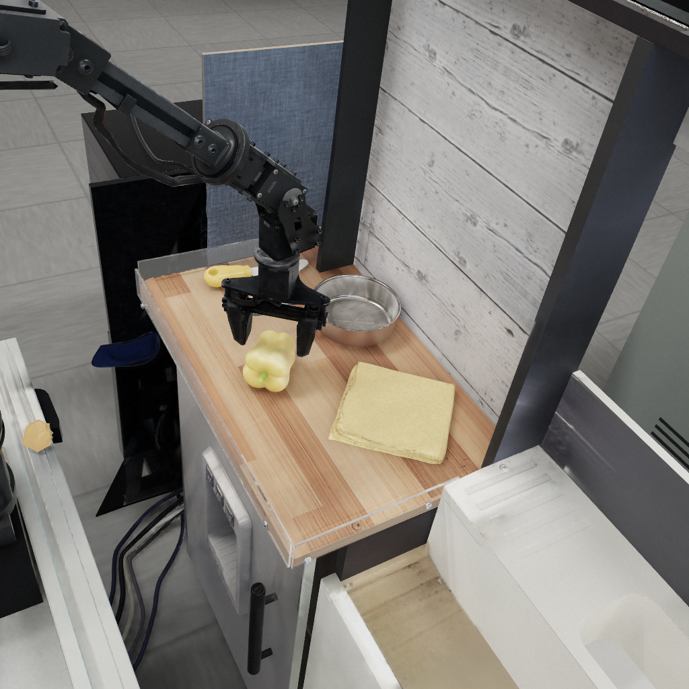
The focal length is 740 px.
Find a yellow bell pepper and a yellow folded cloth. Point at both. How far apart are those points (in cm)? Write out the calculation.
Yellow bell pepper: at (263, 360), depth ≈ 70.4 cm
Yellow folded cloth: at (410, 400), depth ≈ 73.0 cm
Difference across the image ≈ 14.7 cm
Depth difference = 73.0 - 70.4 = 2.6 cm
Straight-line distance = sqrt(difference across the image^2 + depth difference^2) = sqrt(14.7^2 + 2.6^2) = 14.9 cm
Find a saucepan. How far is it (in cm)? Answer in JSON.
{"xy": [375, 310], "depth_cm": 84.2}
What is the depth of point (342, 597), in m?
0.66
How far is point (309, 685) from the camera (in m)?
0.79
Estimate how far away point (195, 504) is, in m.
0.99
